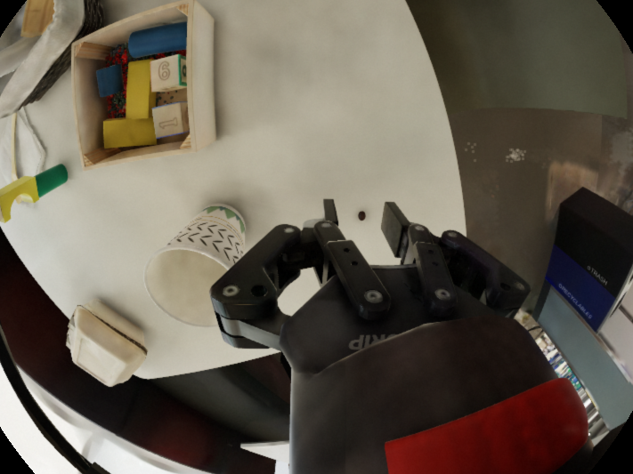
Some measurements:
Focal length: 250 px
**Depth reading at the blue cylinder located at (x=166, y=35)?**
5.5 inches.

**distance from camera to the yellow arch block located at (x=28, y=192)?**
5.7 inches.

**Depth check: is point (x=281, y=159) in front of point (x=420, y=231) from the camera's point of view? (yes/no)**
No.

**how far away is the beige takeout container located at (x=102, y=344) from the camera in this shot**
10.8 inches.

